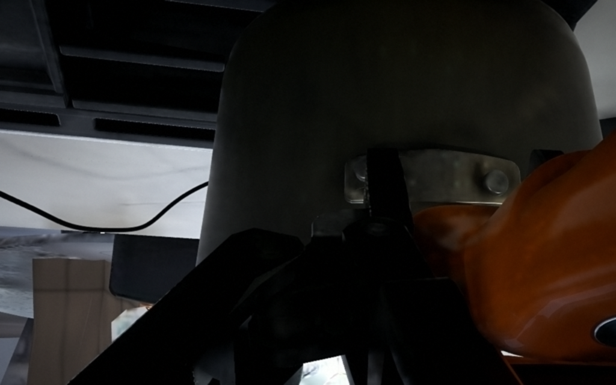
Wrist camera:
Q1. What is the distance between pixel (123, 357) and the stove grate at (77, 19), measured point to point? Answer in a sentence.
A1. In the real scene, pixel (123, 357) and the stove grate at (77, 19) are separated by 32.7 cm, point to point.

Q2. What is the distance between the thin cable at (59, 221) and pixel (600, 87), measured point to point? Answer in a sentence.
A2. In the real scene, the thin cable at (59, 221) and pixel (600, 87) are separated by 36.9 cm, point to point.

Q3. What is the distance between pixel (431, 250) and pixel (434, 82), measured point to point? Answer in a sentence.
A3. In the real scene, pixel (431, 250) and pixel (434, 82) are separated by 10.4 cm, point to point.

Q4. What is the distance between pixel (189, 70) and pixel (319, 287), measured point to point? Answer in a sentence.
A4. In the real scene, pixel (189, 70) and pixel (319, 287) are separated by 35.3 cm, point to point.

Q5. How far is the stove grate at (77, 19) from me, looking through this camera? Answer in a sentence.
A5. The depth of the stove grate at (77, 19) is 38.6 cm.

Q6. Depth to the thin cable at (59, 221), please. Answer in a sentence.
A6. In this image, the depth of the thin cable at (59, 221) is roughly 49.4 cm.

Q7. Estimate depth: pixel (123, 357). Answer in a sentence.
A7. In this image, the depth of pixel (123, 357) is roughly 9.5 cm.

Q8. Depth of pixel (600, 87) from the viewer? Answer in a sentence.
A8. Relative to the camera, pixel (600, 87) sits at a depth of 47.5 cm.

